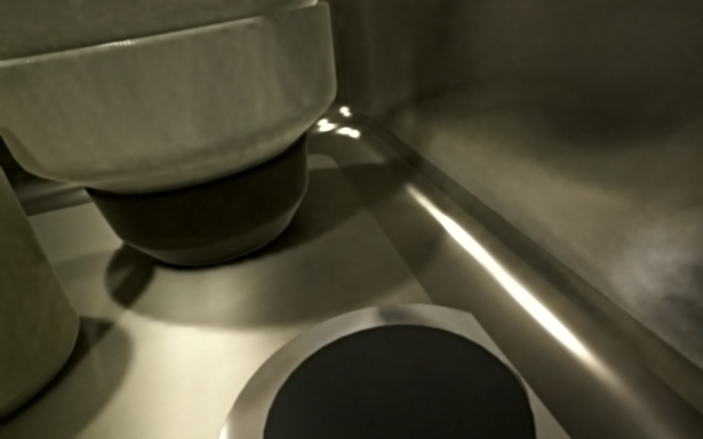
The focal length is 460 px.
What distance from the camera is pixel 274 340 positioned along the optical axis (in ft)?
0.593

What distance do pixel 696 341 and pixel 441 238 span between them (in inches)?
4.61

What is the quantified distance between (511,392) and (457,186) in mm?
122

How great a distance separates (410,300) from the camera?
0.190m

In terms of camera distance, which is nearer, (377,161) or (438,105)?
(438,105)

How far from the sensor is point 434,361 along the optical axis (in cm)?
15.4

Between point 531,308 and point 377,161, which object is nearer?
point 531,308

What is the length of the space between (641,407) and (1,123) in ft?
0.786

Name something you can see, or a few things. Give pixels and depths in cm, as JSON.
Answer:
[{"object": "small dark bowl", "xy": [214, 221], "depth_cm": 21.4}]

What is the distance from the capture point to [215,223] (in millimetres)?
215

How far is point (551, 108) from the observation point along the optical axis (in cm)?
15.8

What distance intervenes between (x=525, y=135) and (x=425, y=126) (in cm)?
10.6

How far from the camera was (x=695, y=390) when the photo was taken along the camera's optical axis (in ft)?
0.381

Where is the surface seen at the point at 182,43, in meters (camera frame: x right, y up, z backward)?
(-0.058, 0.061, -0.159)

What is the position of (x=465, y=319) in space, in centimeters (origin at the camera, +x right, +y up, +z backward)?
(4.3, -3.8, -17.2)

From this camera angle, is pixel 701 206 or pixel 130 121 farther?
pixel 130 121

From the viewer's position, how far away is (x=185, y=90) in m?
0.166

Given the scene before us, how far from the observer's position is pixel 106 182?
0.188 m
